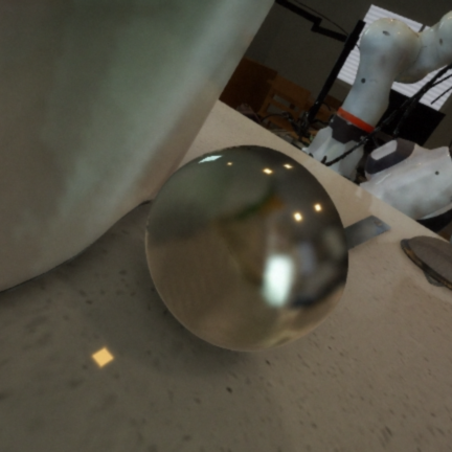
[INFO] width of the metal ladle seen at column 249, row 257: 6.1 centimetres
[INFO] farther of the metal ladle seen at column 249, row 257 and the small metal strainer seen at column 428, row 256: the small metal strainer
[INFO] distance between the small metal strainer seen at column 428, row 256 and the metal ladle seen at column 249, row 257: 24.8 centimetres
